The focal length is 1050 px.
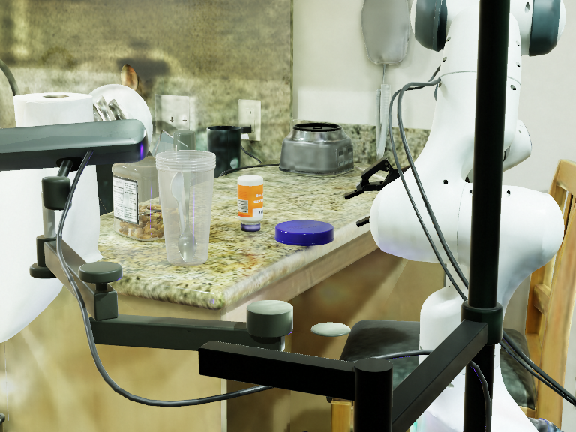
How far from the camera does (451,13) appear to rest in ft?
4.829

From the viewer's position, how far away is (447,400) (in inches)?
55.26

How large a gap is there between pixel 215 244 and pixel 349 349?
0.581 meters

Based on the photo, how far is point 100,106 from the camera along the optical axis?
2465 millimetres

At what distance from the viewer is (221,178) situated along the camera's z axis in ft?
8.502

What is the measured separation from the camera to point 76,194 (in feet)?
5.770

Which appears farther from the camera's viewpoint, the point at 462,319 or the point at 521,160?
the point at 521,160

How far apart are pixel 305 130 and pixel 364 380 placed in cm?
192.4

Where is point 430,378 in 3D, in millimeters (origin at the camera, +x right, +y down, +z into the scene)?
(113, 128, 830)

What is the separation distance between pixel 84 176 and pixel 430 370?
1.072m

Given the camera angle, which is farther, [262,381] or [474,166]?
[474,166]

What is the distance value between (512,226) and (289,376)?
644 mm

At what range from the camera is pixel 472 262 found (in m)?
0.940

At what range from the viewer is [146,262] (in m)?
1.839

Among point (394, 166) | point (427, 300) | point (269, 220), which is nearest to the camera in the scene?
point (427, 300)

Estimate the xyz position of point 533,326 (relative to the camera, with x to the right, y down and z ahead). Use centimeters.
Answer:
(60.3, 27.2, 258.2)

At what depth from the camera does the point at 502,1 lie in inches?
34.72
